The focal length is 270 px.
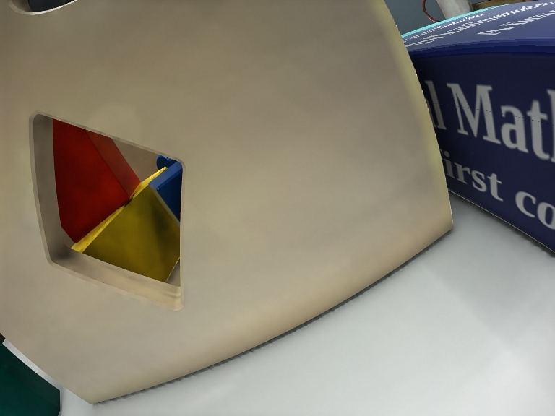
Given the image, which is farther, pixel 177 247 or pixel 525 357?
pixel 177 247

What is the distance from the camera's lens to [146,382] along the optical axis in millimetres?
65

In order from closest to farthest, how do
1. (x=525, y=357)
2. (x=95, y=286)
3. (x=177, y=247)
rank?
(x=525, y=357), (x=95, y=286), (x=177, y=247)

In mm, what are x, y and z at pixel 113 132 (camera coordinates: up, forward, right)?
(13, 40, -28)

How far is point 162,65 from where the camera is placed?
3.8 cm

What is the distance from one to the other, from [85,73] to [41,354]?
0.277ft

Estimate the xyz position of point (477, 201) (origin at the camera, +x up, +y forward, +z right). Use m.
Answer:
(0.002, 0.061, 0.055)

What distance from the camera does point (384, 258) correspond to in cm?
6.1

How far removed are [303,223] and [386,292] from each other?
1.12 inches

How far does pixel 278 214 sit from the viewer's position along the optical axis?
0.169 feet

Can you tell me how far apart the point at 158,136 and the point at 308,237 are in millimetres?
34

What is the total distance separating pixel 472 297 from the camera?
0.046 m

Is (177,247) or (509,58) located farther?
(177,247)

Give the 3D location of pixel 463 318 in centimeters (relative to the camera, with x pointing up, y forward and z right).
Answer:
(-2.3, 4.3, 3.8)

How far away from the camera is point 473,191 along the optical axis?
0.061m

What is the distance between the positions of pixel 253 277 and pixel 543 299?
63 millimetres

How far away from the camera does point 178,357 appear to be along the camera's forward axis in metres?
0.062

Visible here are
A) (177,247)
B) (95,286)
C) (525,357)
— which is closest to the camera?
(525,357)

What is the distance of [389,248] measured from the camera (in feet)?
0.197

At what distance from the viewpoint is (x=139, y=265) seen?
0.078 meters

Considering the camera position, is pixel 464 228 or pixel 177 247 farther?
pixel 177 247

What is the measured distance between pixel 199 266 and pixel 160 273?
42mm

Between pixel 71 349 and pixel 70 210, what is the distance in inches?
1.78
